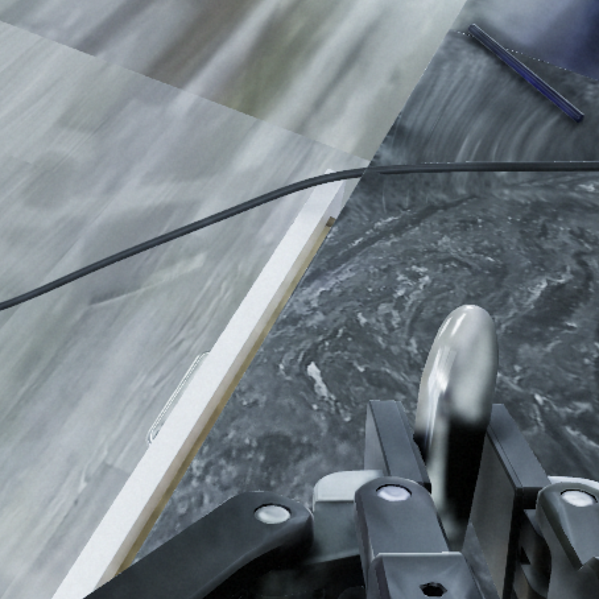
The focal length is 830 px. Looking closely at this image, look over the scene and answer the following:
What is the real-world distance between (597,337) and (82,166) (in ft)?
4.939

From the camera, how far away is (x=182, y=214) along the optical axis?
5.979 feet

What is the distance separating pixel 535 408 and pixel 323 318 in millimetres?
153

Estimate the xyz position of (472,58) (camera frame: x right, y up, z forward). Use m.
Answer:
(0.163, 0.225, 0.789)

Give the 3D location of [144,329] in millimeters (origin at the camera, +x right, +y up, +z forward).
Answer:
(-301, -58, 1612)

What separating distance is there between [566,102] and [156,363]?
1007 mm

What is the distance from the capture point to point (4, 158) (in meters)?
1.867

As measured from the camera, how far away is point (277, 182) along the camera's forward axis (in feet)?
6.308

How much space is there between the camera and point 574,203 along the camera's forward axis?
2.212 feet

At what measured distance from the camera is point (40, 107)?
199.1 cm

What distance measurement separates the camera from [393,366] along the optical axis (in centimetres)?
54.8

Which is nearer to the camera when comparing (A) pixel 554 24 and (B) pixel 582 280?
(B) pixel 582 280

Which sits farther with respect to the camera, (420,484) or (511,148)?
(511,148)

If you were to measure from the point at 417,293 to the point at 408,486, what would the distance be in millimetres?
474

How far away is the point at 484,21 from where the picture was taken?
83.2 cm

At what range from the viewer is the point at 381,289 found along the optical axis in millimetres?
590

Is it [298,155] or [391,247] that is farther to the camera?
[298,155]
